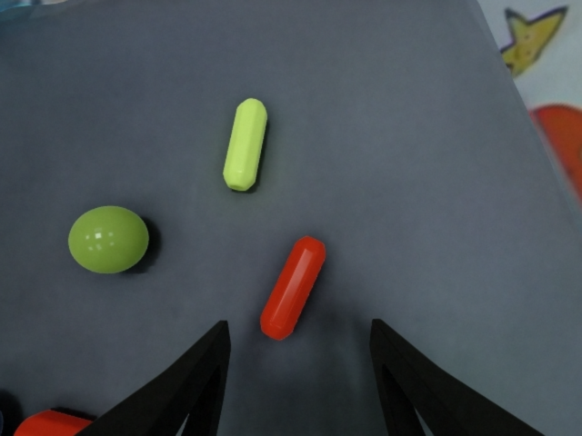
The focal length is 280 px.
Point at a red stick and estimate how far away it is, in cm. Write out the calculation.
Location: (296, 270)
Edge pixels: (270, 336), (316, 239)
Size in the image = √((316 - 270)² + (336 - 239)²) = 107 px
Actual size ≈ 5.4 cm
Distance = focal length · actual size / size in the image = 280 · 5.4 / 107 = 14.1 cm
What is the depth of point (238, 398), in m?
0.148
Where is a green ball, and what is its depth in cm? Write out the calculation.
Location: (124, 247)
Edge pixels: (108, 206), (108, 273)
Size in the image = 273 - 206 = 67 px
Actual size ≈ 3.4 cm
Distance = focal length · actual size / size in the image = 280 · 3.4 / 67 = 14.2 cm
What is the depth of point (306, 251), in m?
0.144
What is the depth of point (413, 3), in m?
0.197
